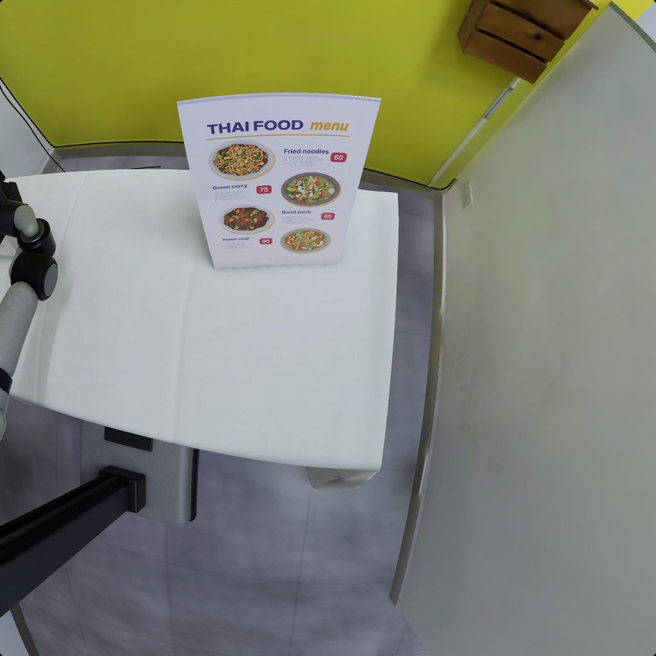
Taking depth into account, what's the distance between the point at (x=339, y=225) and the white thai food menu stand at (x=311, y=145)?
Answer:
That's roughly 14.9 cm.
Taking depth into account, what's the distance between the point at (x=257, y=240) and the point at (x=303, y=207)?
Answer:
That's roughly 9.3 cm.
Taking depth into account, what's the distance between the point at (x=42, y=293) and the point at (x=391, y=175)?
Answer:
That's roughly 141.7 cm.
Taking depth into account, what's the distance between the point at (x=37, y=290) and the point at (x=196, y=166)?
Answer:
That's roughly 27.4 cm.
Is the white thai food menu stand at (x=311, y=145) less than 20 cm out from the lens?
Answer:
No.
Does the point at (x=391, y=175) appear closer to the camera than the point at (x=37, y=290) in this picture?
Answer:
No.
